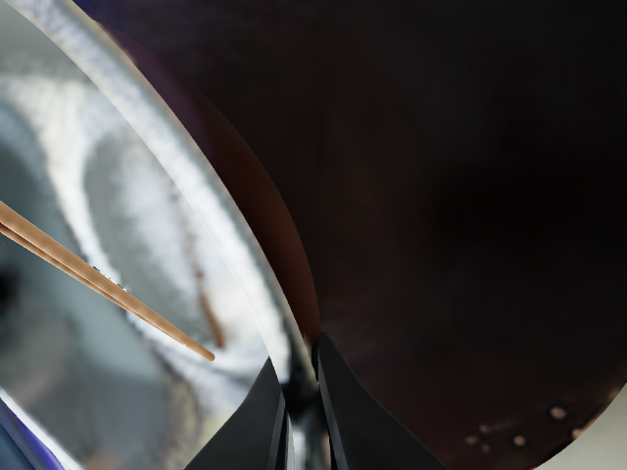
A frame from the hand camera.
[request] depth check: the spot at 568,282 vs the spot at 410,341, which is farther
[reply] spot at 410,341
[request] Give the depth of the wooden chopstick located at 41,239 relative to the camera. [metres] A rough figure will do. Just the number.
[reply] 0.15
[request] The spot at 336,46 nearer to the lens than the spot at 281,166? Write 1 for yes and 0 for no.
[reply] 1
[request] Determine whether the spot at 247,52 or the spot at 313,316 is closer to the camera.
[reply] spot at 313,316
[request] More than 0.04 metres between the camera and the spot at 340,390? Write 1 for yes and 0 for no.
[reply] 1
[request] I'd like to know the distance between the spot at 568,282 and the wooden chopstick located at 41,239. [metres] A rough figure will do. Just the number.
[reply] 0.19
